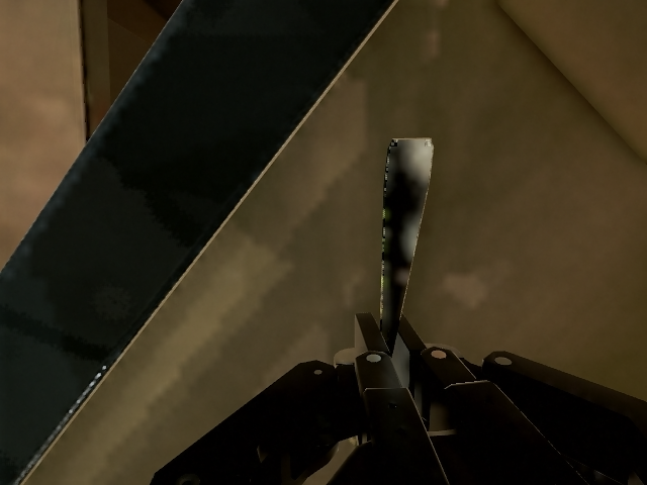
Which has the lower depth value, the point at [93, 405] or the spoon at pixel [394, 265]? the spoon at pixel [394, 265]
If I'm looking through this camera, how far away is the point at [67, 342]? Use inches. 2.1 inches
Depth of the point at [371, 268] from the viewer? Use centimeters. 19.1 centimeters
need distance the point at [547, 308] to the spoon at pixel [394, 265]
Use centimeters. 12.1 centimeters
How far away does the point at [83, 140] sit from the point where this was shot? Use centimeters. 17.1 centimeters
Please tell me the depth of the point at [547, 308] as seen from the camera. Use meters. 0.203 meters
